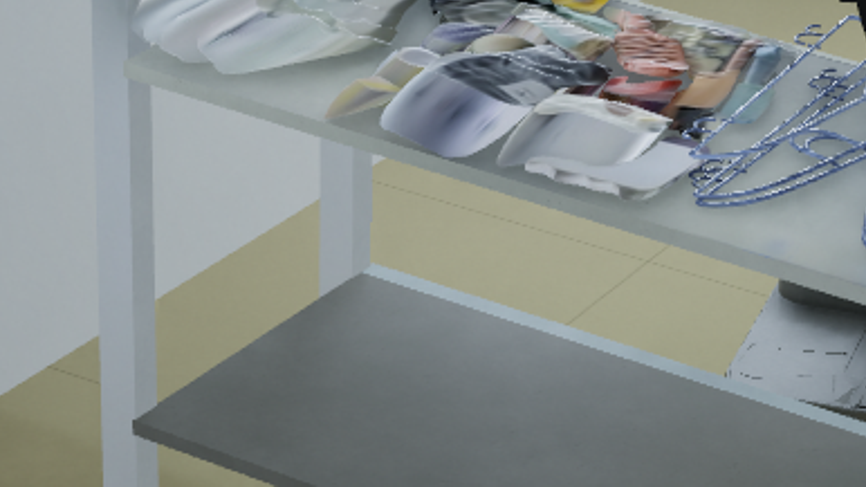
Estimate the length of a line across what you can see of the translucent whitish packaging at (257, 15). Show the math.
Real size ≈ 31.8 cm
Edges: (132, 15), (401, 15)
Size in the image = 401 − 132 = 269 px
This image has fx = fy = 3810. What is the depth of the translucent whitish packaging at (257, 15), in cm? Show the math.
Distance = focal length × real size / size in the image = 3810 × 31.8 / 269 = 450.4 cm
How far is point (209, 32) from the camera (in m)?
4.34
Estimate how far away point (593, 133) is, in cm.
416.5
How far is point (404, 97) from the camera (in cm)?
420.1
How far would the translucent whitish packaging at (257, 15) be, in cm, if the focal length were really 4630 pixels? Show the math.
Distance = focal length × real size / size in the image = 4630 × 31.8 / 269 = 547.3 cm
